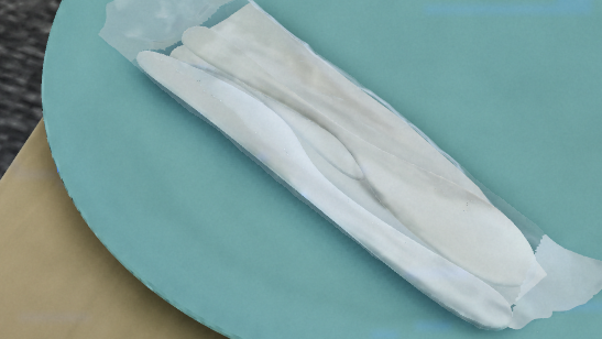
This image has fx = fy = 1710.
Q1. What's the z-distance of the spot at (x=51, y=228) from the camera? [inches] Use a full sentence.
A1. The camera depth at the spot at (x=51, y=228) is 24 inches.

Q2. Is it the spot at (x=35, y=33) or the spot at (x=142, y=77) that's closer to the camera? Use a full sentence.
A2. Weighing the spot at (x=35, y=33) against the spot at (x=142, y=77) for camera distance, the nearer is the spot at (x=142, y=77).

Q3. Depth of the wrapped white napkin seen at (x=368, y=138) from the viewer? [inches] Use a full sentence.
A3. Relative to the camera, the wrapped white napkin seen at (x=368, y=138) sits at a depth of 24 inches.

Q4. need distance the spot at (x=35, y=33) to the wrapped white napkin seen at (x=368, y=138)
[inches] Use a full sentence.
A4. distance from the spot at (x=35, y=33) to the wrapped white napkin seen at (x=368, y=138) is roughly 44 inches

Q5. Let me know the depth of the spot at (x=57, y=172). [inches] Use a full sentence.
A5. From the viewpoint of this photo, the spot at (x=57, y=172) is 24 inches away.

